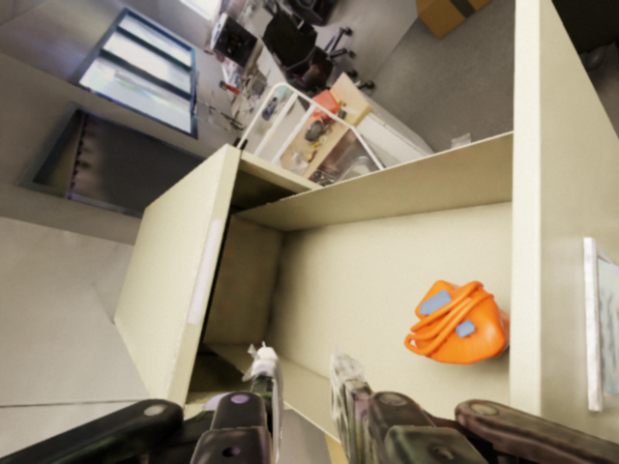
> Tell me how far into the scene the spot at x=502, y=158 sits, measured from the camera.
319 millimetres
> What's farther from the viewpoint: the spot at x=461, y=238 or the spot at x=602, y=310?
the spot at x=461, y=238
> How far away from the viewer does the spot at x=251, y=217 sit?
744 millimetres
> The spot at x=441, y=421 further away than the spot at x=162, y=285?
no
